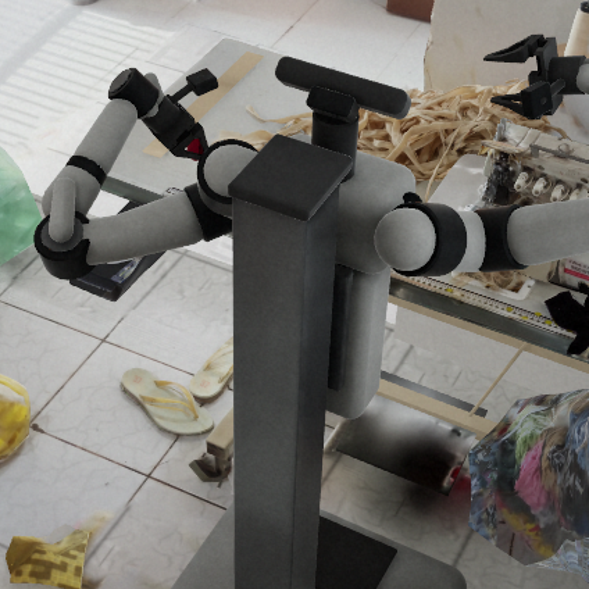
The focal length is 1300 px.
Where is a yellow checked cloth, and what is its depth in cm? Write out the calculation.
Location: (64, 545)
Opposite edges: (8, 549), (84, 559)
Span in pixels = sqrt((84 - 8)^2 + (559 - 549)^2) = 77 px
Physical span: about 16.3 cm
Depth = focal length * physical span / span in pixels = 1300 * 16.3 / 77 = 275.2 cm
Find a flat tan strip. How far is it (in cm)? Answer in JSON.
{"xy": [245, 65], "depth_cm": 267.5}
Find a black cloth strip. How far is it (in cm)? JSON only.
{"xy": [578, 321], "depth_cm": 208.0}
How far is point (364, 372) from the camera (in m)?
1.866
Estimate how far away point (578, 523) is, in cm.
212.3
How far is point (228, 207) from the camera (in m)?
1.802
